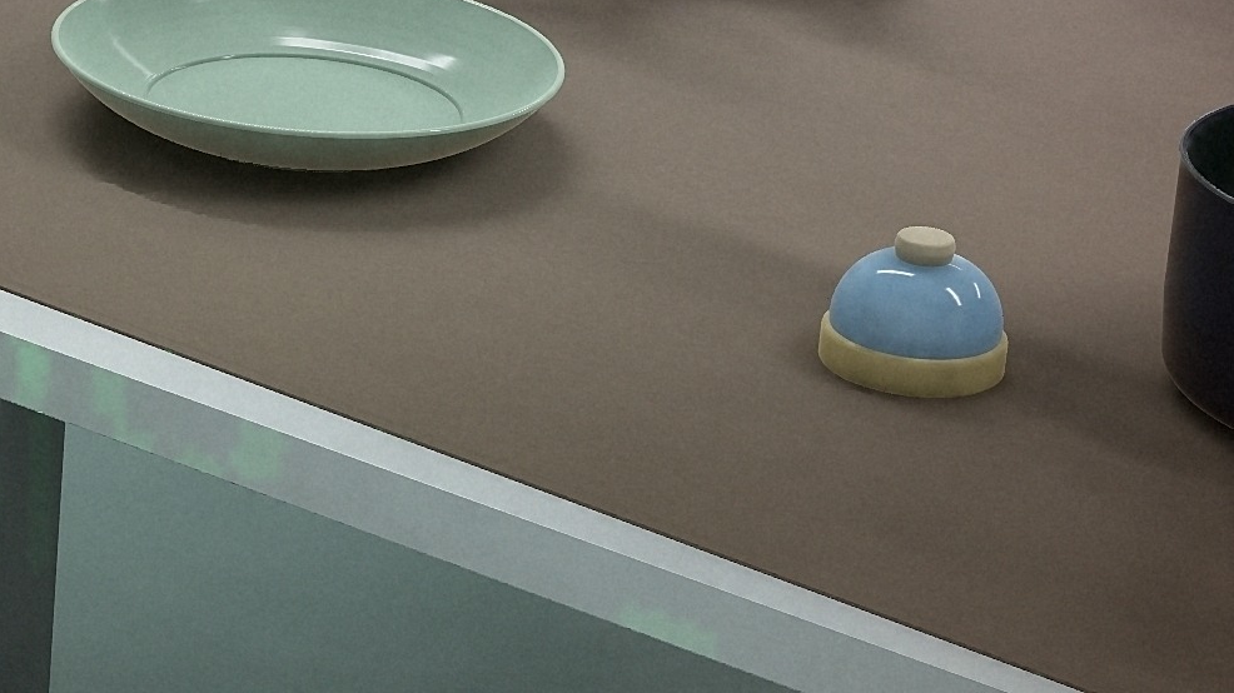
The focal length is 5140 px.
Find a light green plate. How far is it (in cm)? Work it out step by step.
Pixel: (342, 51)
Edge pixels: (57, 55), (560, 86)
Size in the image = sqrt((560 - 57)**2 + (86 - 55)**2) = 504 px
Actual size ~ 19.2 cm
Distance = focal length * actual size / size in the image = 5140 * 19.2 / 504 = 195.8 cm
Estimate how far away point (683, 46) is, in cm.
210.5
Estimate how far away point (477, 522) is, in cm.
165.1
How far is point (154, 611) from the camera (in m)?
3.348
